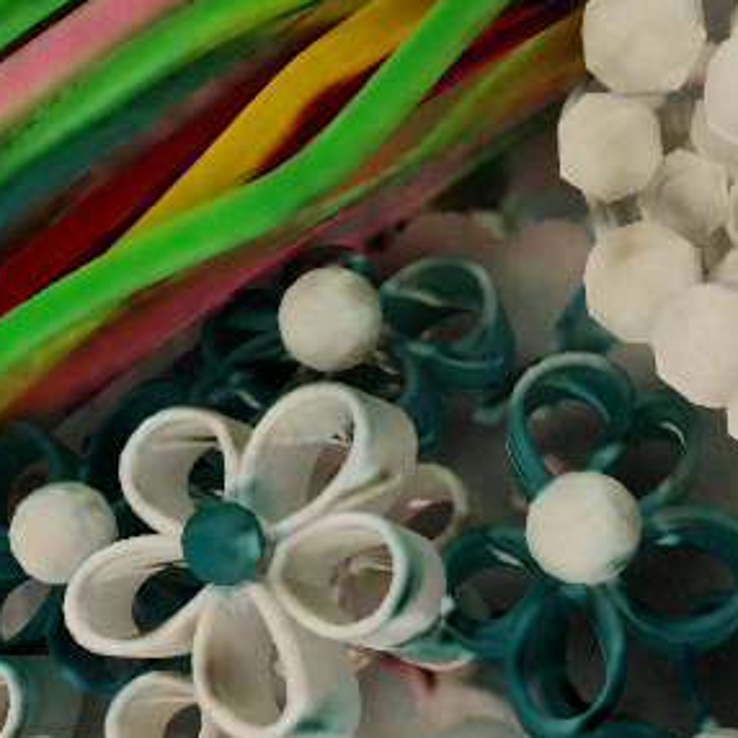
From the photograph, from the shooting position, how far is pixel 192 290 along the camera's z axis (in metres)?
0.21

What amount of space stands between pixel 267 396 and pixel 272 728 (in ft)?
0.18

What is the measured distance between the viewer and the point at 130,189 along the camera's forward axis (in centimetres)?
21.0

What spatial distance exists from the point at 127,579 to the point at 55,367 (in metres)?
0.04

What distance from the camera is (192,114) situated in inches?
8.47

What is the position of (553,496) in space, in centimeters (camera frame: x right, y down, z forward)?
(2.2, 1.5, 18.0)

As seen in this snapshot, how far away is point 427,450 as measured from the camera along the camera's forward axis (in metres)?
0.21

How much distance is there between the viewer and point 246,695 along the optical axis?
18.5cm

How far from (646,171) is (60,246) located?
8.2cm

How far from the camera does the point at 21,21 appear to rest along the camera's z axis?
0.20 metres

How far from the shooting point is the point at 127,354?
0.22 m

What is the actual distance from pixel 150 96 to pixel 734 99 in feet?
0.26

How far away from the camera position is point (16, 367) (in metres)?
0.21

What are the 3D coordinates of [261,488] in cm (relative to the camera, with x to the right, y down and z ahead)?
(-1.3, 1.5, 18.9)
